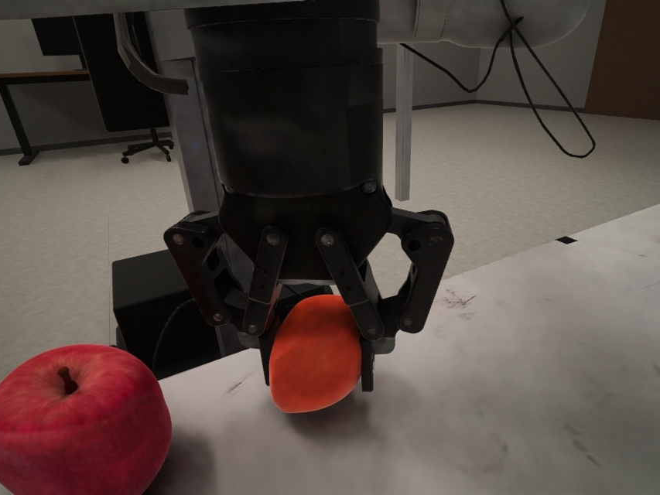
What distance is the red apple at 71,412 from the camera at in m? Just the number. 0.166
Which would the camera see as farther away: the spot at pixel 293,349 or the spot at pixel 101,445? spot at pixel 293,349
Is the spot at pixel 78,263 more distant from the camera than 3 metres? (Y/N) N.
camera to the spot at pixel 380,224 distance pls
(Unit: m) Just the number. 0.180
